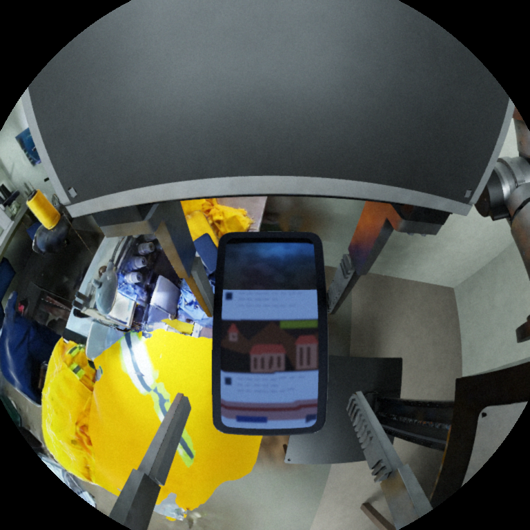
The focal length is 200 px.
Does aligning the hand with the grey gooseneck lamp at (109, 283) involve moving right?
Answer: no
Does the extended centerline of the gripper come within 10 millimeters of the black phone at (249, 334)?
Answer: no
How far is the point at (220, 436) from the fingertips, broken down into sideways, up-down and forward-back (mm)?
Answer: left 100 millimeters / down 334 millimeters / forward 171 millimeters
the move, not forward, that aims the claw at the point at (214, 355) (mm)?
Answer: left 37 millimeters / up 10 millimeters
